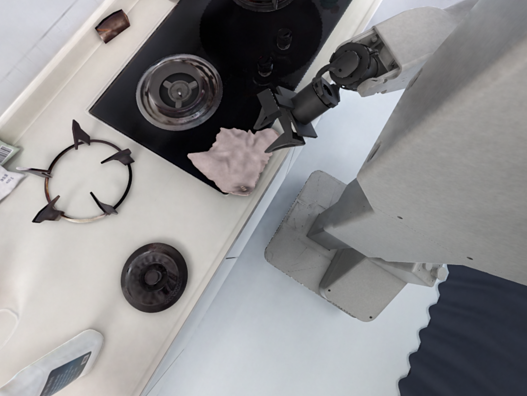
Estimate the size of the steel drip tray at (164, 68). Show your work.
True span ≈ 21.4 cm
Edge pixels: (136, 92), (222, 92)
Apparent span = 222 - 136 = 86 px
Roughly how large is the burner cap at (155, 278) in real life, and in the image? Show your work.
True span ≈ 13.7 cm
Edge pixels: (131, 254), (177, 300)
Apparent span = √((177 - 131)² + (300 - 254)²) = 65 px
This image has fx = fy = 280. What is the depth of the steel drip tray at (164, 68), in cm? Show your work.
Distance = focal length × true span / apparent span = 280 × 21.4 / 86 = 69.7 cm
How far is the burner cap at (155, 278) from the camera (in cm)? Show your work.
Distance = focal length × true span / apparent span = 280 × 13.7 / 65 = 59.0 cm
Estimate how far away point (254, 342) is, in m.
1.38
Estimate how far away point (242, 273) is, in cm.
145.5
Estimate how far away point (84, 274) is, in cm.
59.9
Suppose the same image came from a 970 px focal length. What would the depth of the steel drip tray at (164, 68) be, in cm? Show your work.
Distance = focal length × true span / apparent span = 970 × 21.4 / 86 = 241.4 cm
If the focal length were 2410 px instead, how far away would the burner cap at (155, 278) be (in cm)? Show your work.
Distance = focal length × true span / apparent span = 2410 × 13.7 / 65 = 508.0 cm
